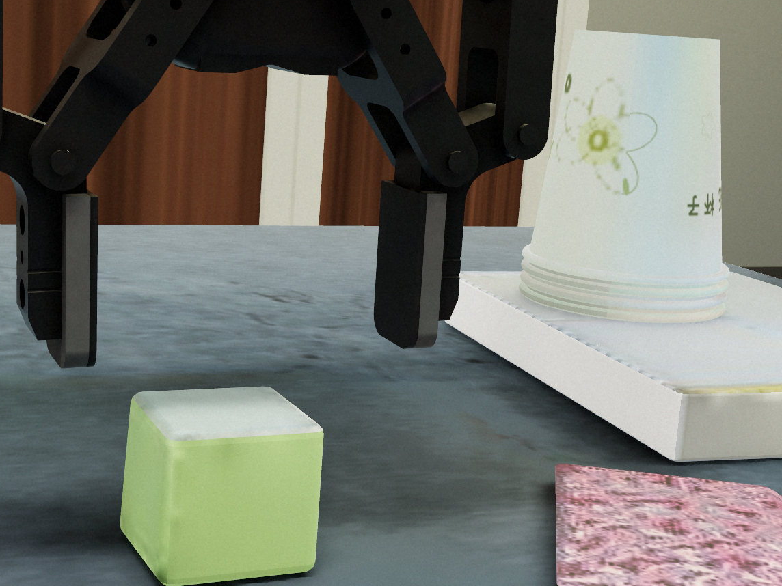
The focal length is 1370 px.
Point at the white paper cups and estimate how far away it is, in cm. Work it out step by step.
Location: (655, 132)
Edge pixels: (624, 282), (641, 34)
Size in the image = √((641 - 624)² + (282 - 34)²) = 249 px
Physical size ≈ 8.9 cm
Distance = focal length · physical size / size in the image = 1370 · 8.9 / 249 = 49.0 cm
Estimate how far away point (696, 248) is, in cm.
49.9
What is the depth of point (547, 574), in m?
0.319
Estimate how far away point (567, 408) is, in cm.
45.9
